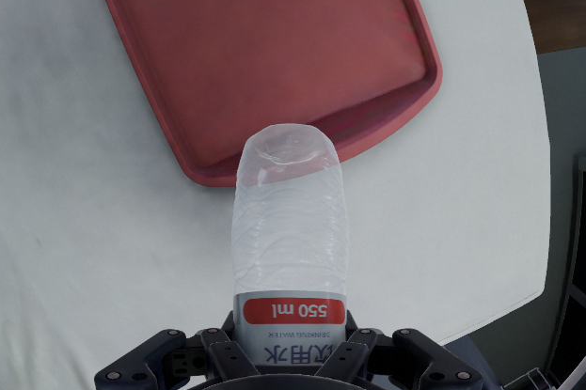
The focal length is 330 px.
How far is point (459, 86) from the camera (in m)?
0.292
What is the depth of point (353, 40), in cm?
26.9
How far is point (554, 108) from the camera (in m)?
1.065
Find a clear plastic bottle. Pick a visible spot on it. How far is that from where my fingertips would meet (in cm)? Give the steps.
Where the fingertips would meet: at (289, 323), depth ≈ 19.7 cm
Clear plastic bottle: at (268, 236), depth ≈ 16.8 cm
Forward = object depth - fingertip depth = 16.8 - 19.7 = -2.9 cm
Right of the fingertips ≈ -1.0 cm
Down from the fingertips ≈ -5.8 cm
Total distance = sqrt(forward^2 + right^2 + down^2) = sqrt((-2.9)^2 + (-1.0)^2 + (-5.8)^2) = 6.6 cm
